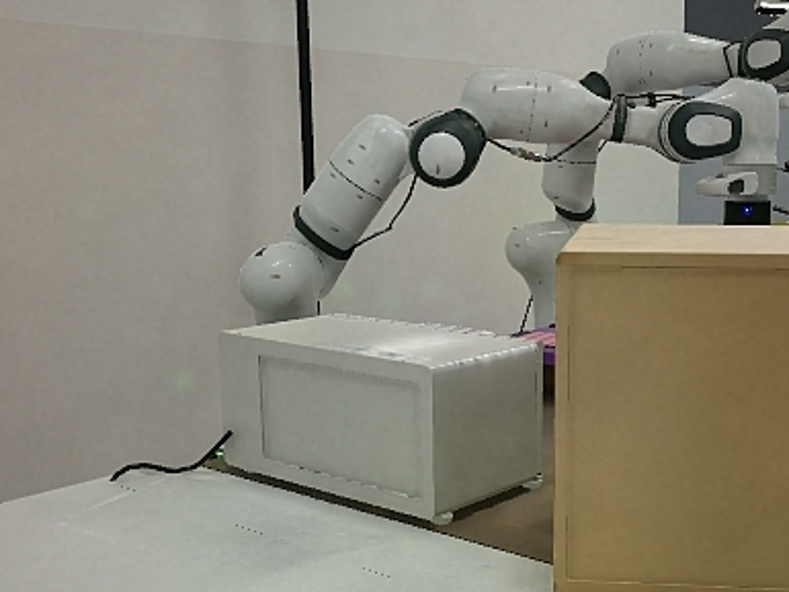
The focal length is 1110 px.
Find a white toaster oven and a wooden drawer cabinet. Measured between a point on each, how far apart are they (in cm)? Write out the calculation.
White toaster oven: at (410, 447), depth ~ 124.5 cm
Wooden drawer cabinet: at (751, 427), depth ~ 100.2 cm
Gap in the image plane ~ 33.3 cm
Depth gap = 124.5 - 100.2 = 24.3 cm
Total distance = sqrt(gap in the image plane**2 + depth gap**2) = sqrt(33.3**2 + 24.3**2) = 41.2 cm
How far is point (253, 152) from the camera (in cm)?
226.9
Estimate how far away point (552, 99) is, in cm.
167.9
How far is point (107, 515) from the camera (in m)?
1.30
